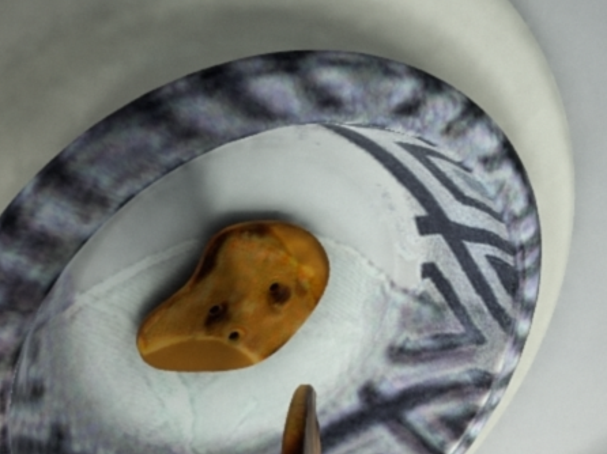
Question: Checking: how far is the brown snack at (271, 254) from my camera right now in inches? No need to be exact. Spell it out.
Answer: Seven inches

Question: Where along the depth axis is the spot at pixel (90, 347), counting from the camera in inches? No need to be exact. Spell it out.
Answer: Seven inches

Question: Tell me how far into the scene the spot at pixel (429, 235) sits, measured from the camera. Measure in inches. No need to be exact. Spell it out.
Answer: Eight inches

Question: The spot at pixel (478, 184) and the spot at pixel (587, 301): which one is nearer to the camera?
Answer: The spot at pixel (478, 184)

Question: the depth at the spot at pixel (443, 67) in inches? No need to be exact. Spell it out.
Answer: Seven inches

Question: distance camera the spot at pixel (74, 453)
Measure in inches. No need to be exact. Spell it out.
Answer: Seven inches

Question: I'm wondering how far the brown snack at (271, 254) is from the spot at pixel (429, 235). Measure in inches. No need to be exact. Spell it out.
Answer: Two inches

